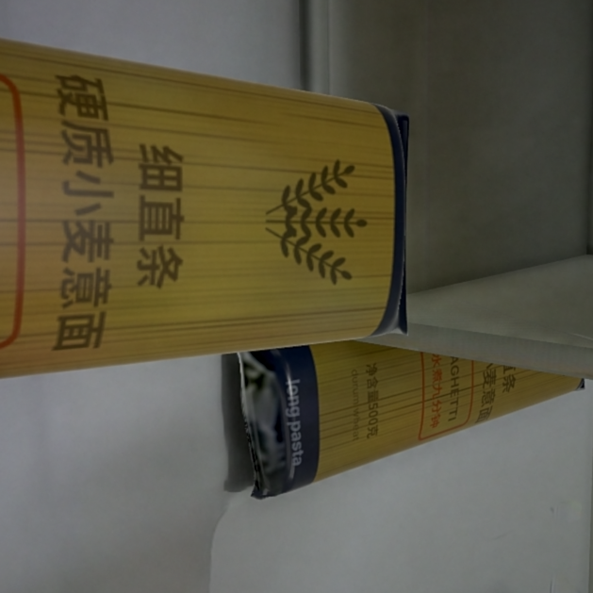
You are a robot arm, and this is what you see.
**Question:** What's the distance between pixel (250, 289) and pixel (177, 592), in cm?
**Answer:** 20.3 centimeters

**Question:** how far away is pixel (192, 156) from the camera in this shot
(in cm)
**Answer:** 20.7 centimeters

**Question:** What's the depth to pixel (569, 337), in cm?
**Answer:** 32.7 centimeters

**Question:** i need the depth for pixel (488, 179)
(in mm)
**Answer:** 477 millimeters

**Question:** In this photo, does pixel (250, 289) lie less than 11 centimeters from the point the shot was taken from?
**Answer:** no

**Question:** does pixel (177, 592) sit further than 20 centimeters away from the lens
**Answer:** yes

